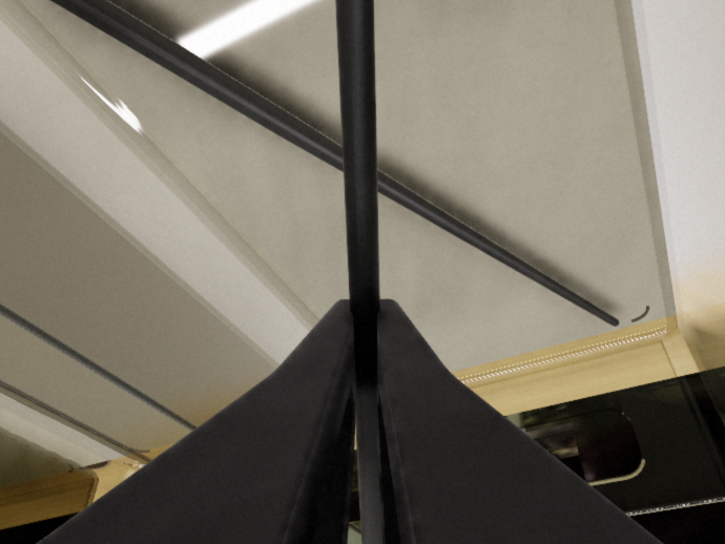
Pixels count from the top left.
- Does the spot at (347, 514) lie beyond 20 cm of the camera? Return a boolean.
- false
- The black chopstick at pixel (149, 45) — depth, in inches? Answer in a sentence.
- Looking through the camera, the black chopstick at pixel (149, 45) is about 5.9 in away.
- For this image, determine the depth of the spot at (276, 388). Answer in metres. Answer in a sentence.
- Looking through the camera, the spot at (276, 388) is about 0.062 m away.
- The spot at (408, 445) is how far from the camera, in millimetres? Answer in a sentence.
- From the lens, the spot at (408, 445) is about 49 mm away.
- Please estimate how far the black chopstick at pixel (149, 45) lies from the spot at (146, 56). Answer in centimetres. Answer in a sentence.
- Measured point to point, the black chopstick at pixel (149, 45) and the spot at (146, 56) are 0.4 cm apart.
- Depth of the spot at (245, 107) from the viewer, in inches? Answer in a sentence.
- The estimated depth of the spot at (245, 107) from the camera is 6.4 in.
